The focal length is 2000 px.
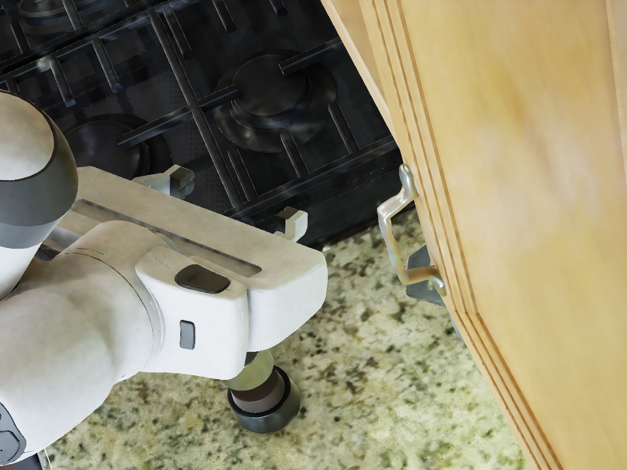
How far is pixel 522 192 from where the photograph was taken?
2.489 feet

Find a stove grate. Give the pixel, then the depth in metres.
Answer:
(191, 110), 1.837 metres

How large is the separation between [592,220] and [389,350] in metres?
1.076

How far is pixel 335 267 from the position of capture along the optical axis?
1.774 meters

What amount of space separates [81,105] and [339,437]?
1.482 ft

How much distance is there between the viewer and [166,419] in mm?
1726

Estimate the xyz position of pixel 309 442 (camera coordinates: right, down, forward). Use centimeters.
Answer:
(-0.4, 17.6, 168.8)

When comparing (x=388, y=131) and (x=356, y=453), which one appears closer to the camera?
(x=356, y=453)

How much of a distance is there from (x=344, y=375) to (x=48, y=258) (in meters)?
0.485

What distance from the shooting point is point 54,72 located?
1.893 metres

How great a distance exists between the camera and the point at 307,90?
1856mm

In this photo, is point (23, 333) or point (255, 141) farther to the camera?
point (255, 141)

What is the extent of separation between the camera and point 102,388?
1187 mm

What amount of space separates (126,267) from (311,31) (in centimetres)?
74.2

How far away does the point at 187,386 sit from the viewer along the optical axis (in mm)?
1740

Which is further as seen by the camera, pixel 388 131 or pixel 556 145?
pixel 388 131

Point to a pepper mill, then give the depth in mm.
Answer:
(251,405), 1659 mm

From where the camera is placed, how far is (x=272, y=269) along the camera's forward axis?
1.259 meters

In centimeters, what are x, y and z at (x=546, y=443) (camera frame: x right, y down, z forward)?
(12.1, 10.8, 103.4)
